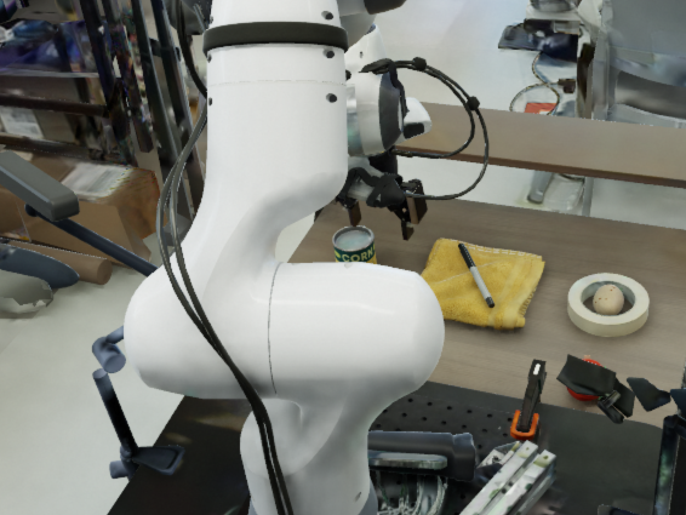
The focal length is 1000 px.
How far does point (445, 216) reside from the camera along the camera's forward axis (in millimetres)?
1675

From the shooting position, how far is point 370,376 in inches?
29.76

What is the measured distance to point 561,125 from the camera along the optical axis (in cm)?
162.1

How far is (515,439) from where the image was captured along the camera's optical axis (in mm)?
1182

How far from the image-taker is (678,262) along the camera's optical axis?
1.518 metres

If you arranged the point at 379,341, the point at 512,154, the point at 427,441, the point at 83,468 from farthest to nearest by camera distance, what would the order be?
the point at 83,468 → the point at 512,154 → the point at 427,441 → the point at 379,341

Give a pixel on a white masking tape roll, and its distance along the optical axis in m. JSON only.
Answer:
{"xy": [590, 285], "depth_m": 1.464}

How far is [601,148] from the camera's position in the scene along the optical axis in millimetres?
1554

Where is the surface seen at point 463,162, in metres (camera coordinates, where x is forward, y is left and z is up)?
(3.076, -0.372, 0.292)

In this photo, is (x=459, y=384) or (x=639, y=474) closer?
(x=639, y=474)

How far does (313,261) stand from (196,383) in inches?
33.40

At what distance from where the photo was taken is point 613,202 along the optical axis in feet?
9.311

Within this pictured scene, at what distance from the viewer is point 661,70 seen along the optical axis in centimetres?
223.1

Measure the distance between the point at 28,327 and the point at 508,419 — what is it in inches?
70.09

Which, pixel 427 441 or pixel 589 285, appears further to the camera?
pixel 589 285

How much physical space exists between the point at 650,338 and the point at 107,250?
750 millimetres

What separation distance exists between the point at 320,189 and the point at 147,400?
68.87 inches

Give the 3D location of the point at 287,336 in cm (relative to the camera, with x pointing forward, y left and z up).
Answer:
(75.2, 4.1, -5.9)
